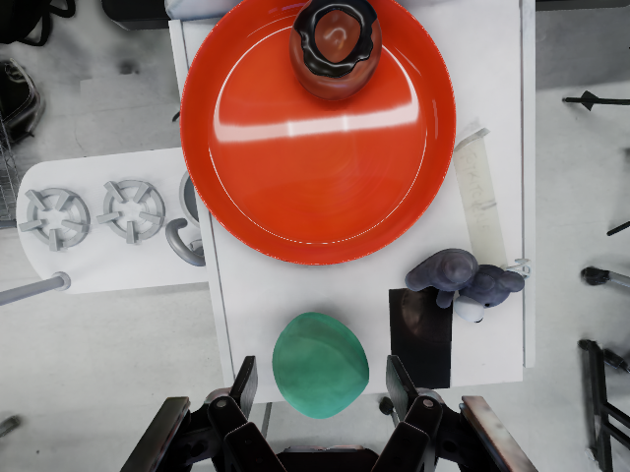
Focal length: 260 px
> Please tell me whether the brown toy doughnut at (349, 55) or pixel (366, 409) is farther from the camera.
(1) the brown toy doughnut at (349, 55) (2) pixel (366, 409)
2
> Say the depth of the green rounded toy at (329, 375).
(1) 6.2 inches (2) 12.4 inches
1
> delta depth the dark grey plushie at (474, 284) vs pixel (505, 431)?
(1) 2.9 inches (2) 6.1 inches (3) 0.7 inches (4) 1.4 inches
1
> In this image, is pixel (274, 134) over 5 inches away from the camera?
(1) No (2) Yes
2
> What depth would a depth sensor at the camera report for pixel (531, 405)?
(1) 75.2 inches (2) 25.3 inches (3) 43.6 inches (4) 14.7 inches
3
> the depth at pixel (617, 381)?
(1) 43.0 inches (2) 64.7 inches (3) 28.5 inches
1
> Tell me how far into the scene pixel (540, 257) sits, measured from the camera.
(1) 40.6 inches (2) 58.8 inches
1
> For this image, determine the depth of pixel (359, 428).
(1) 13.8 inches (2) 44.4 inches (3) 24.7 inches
2
